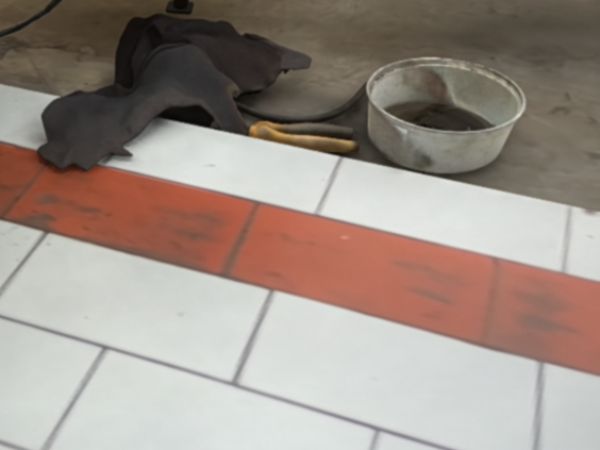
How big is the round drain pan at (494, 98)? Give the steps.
Real size ≈ 14.8 cm
Edges: (368, 115), (521, 115)
Size in the image = 521 − 368 = 153 px
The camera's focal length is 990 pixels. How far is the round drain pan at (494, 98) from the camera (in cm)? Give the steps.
Distance = focal length × real size ÷ size in the image = 990 × 14.8 ÷ 153 = 95.8 cm
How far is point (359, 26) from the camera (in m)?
1.238
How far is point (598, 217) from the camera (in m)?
0.868
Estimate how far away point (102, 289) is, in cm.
80.0
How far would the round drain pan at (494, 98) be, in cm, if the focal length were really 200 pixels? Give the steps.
Distance = focal length × real size ÷ size in the image = 200 × 14.8 ÷ 153 = 19.3 cm
